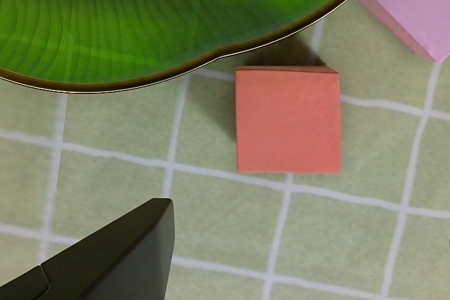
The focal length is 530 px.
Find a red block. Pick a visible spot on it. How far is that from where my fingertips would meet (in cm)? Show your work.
Where the fingertips would meet: pixel (311, 225), depth ~ 10.9 cm
Red block: pixel (279, 124), depth ~ 17.3 cm
Forward = object depth - fingertip depth = 17.3 - 10.9 = 6.4 cm
Right of the fingertips ~ -0.4 cm
Down from the fingertips ~ -2.0 cm
Total distance = sqrt(forward**2 + right**2 + down**2) = sqrt(6.4**2 + (-0.4)**2 + (-2.0)**2) = 6.7 cm
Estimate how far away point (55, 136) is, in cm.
21.2
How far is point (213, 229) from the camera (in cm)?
21.6
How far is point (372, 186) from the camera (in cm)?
21.2
